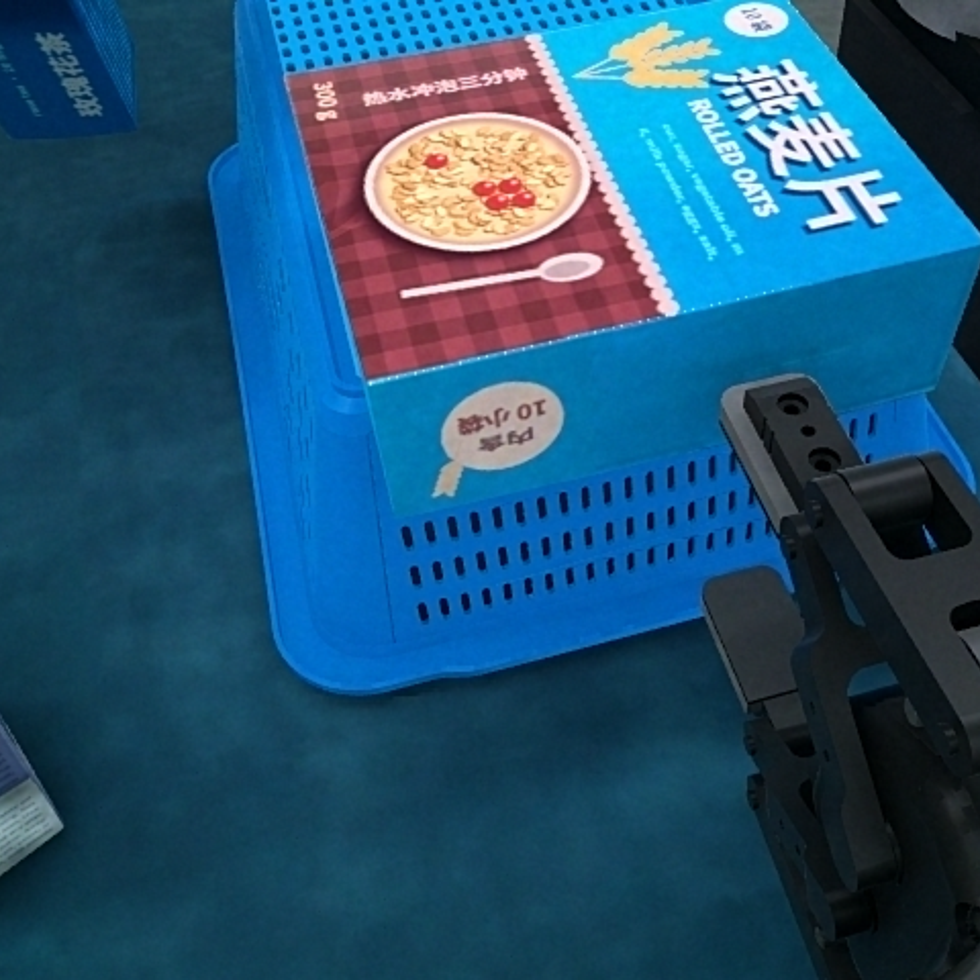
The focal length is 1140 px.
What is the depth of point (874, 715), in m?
0.209
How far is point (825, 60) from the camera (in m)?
0.346
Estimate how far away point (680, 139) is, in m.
0.323
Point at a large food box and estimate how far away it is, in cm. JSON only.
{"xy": [644, 239], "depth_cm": 29.6}
